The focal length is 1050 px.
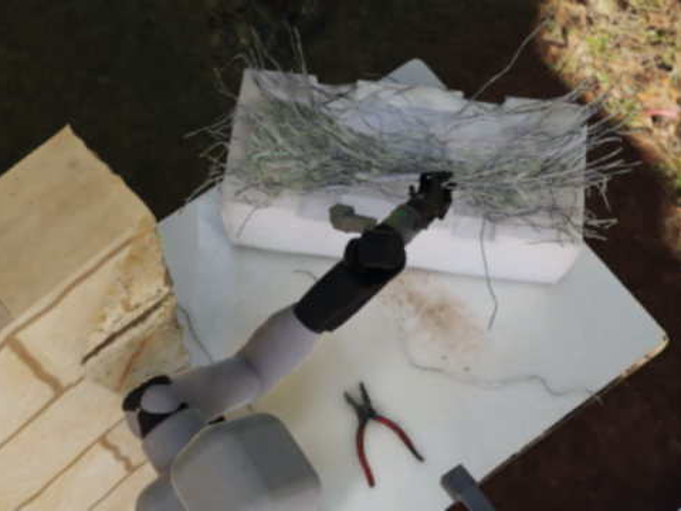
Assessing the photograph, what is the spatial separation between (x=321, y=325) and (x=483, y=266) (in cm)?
43.8

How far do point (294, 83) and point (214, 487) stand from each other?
0.99 metres

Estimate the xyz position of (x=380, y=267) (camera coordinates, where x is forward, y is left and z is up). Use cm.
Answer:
(174.4, -6.7, -2.0)

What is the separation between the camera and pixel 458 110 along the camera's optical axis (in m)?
1.99

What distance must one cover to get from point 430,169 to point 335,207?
230 millimetres

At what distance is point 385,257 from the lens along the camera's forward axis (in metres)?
1.66

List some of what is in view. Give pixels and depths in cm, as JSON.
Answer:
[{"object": "red handled pliers", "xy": [368, 412], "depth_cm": 196.6}]

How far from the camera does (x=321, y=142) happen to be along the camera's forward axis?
6.511 ft

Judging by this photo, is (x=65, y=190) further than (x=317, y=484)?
Yes

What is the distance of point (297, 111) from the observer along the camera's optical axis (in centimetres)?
195.0

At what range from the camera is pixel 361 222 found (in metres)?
1.80

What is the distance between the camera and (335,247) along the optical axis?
6.732 ft

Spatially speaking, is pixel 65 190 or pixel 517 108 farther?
pixel 517 108

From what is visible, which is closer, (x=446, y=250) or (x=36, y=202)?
(x=36, y=202)

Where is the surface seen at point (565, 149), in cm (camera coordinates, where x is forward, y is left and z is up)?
(195.9, -41.7, 19.6)

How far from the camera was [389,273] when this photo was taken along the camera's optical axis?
5.686 feet

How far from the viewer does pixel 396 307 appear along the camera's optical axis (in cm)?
203.5

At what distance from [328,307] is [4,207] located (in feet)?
1.74
